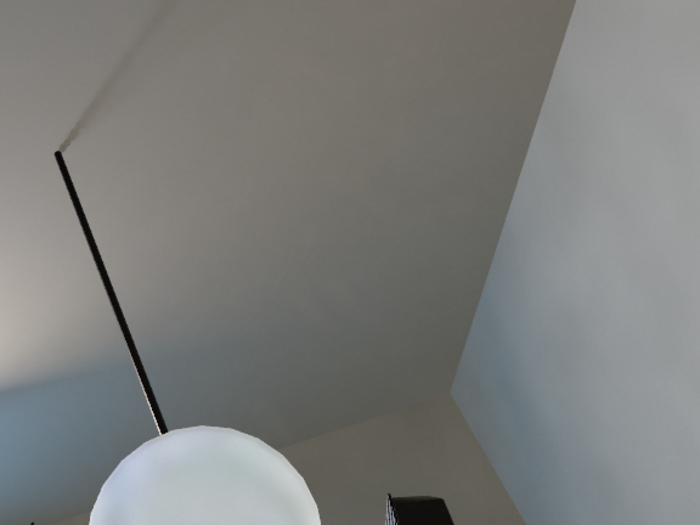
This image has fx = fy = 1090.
Q: how much sideways and how much vertical for the gripper to target the spot at x=192, y=457
In centimetres, please.
A: Left: 0.3 cm; up: 1.3 cm.
Q: How far from the tips of my gripper is the spot at x=156, y=462, in centimetres?
A: About 1.6 cm.
Q: Check: the spot at x=283, y=462 lies to the left of the end effector?
A: No.
Q: how much further forward from the jaw tips to the spot at x=283, y=462
In centimetres, please.
A: About 0.6 cm.
Q: What's the approach-axis offset to the spot at x=192, y=457 from the fingertips, in centimetres?
A: About 0.6 cm.
